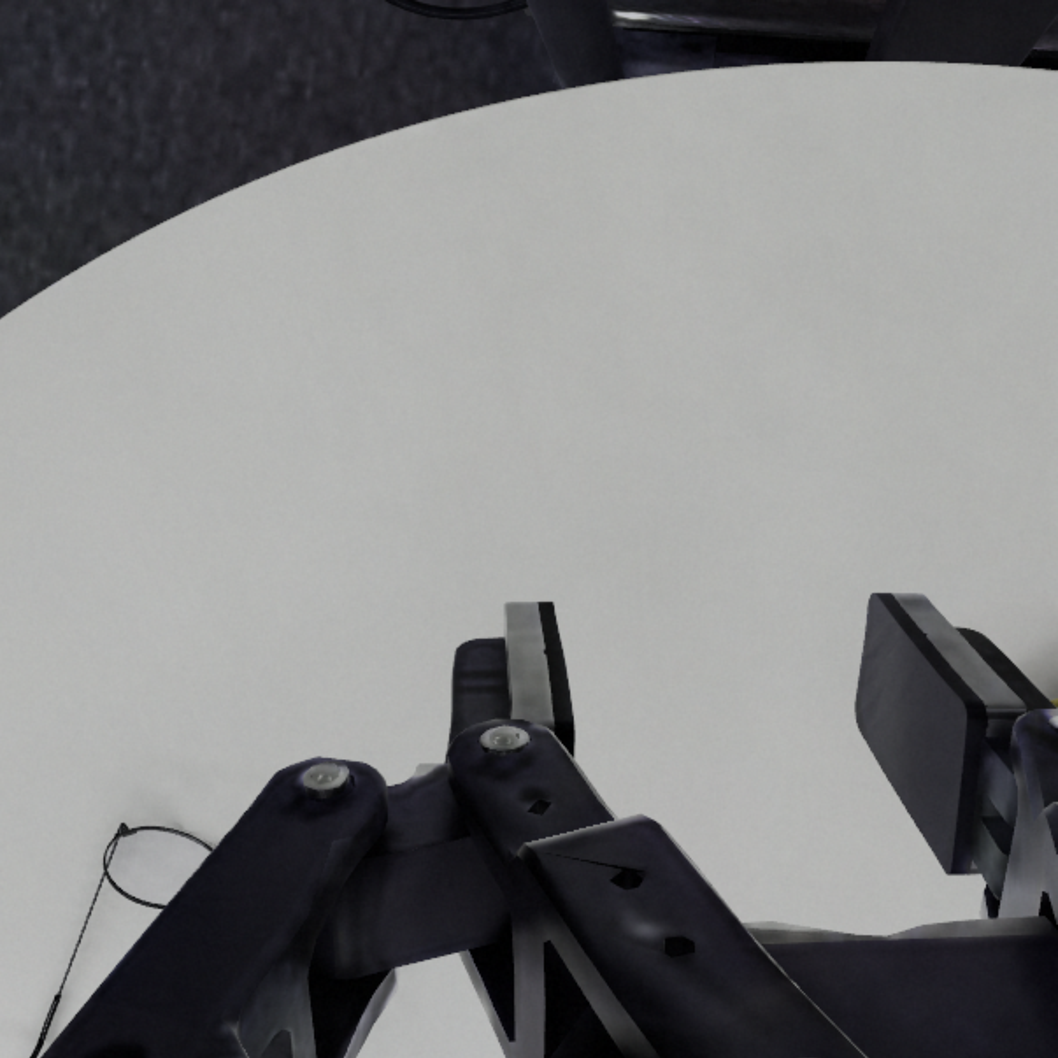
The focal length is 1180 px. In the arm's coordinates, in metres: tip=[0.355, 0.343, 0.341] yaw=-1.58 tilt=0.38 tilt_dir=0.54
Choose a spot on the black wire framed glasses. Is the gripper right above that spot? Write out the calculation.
Black wire framed glasses: pixel (165, 867)
Where the gripper would land: (714, 552)
Offset right in the picture ≈ -0.209 m
Offset up in the picture ≈ -0.120 m
Picture right, in the arm's axes = (cos(yaw), sin(yaw)) = (cos(-1.58), sin(-1.58)) = (-0.009, -1.000)
Picture up, in the arm's axes = (-sin(yaw), cos(yaw)) = (1.000, -0.009)
Move = offset right × picture right + offset up × picture up = -0.209 × (-0.009, -1.000) + (-0.120) × (1.000, -0.009) = (-0.118, 0.210) m
Target = tip + move = (0.355, 0.343) + (-0.118, 0.210) = (0.237, 0.553) m
Length of the move = √((-0.118)² + 0.210²) = 0.241 m
Lined up (within 0.02 m)? 0.241 ≥ 0.02, so no
